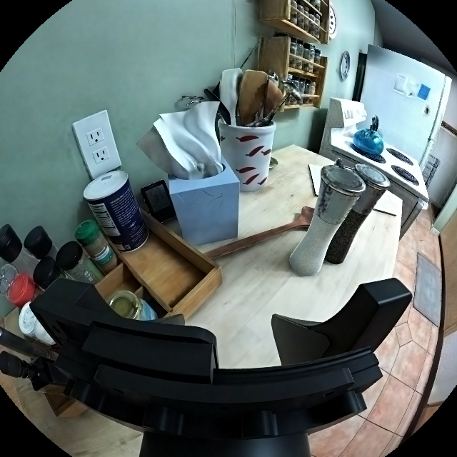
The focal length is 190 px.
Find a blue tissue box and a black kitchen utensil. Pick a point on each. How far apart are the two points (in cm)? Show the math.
Blue tissue box: pixel (215, 214), depth: about 32.4 cm
Black kitchen utensil: pixel (210, 94), depth: about 29.8 cm
Offset across the image: about 23.0 cm
Depth offset = 32.4 - 29.8 = 2.6 cm
Total distance = sqrt(offset across the image^2 + depth offset^2) = sqrt(23.0^2 + 2.6^2) = 23.1 cm
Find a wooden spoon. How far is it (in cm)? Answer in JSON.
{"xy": [239, 244], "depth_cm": 35.4}
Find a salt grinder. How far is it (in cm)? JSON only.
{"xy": [305, 251], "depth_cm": 29.4}
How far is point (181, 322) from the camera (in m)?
0.135
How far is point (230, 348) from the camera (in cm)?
23.8
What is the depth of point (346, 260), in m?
0.340
